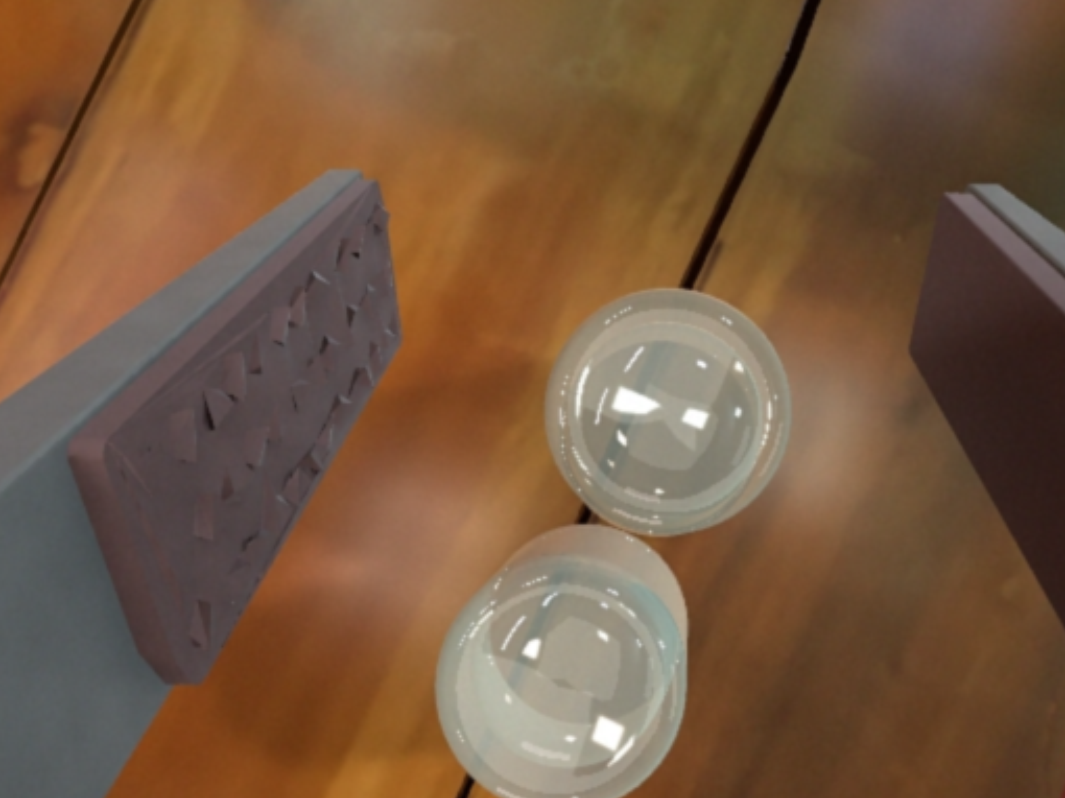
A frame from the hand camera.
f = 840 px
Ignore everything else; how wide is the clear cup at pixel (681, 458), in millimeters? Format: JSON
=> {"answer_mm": 41}
